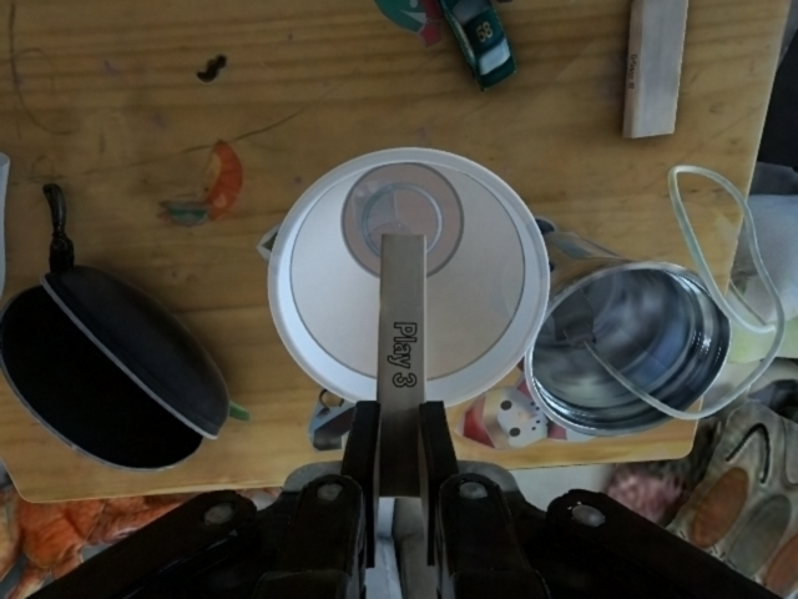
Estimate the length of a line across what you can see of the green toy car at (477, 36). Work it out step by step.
Physical span ~ 2.5 cm
Edge pixels: (459, 46), (500, 26)
Span in the image = sqrt((500 - 459)**2 + (46 - 26)**2) = 46 px
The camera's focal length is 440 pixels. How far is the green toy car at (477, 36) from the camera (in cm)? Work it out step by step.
Distance = focal length * physical span / span in the image = 440 * 2.5 / 46 = 23.9 cm
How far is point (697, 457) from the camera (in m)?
1.003
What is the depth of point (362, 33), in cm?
26.6
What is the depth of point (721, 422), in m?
1.012
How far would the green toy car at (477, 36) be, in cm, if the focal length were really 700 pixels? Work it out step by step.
Distance = focal length * physical span / span in the image = 700 * 2.5 / 46 = 38.0 cm
